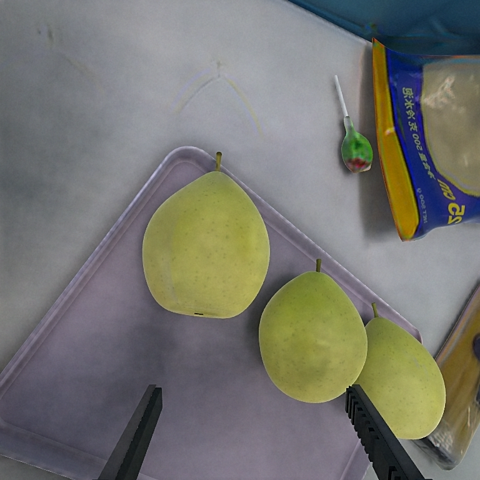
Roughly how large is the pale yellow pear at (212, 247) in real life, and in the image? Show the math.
Real size ≈ 7.6 cm
Opposite edges: (156, 301), (256, 207)
Size in the image = √((256 - 156)² + (301 - 207)²) = 137 px
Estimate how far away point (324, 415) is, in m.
0.274
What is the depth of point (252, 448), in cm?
24.8
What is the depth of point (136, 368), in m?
0.212
